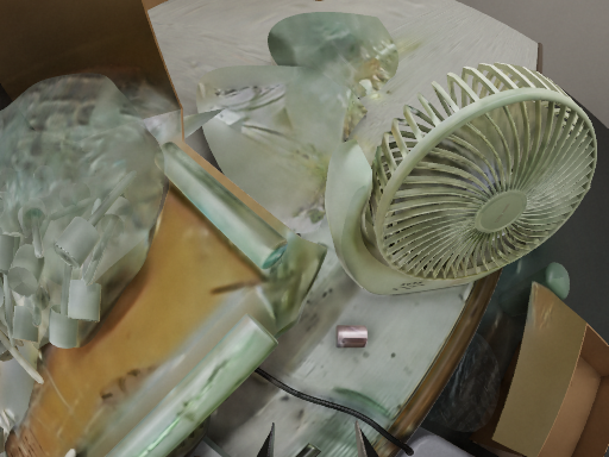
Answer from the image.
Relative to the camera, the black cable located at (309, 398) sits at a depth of 0.21 m.
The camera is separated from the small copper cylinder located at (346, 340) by 0.22 m.
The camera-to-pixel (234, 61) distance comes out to 0.45 m.
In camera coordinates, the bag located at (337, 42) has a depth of 0.40 m.
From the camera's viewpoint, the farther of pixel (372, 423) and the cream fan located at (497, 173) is pixel (372, 423).
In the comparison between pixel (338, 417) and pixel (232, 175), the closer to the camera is pixel (338, 417).
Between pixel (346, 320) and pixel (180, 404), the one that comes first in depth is pixel (180, 404).
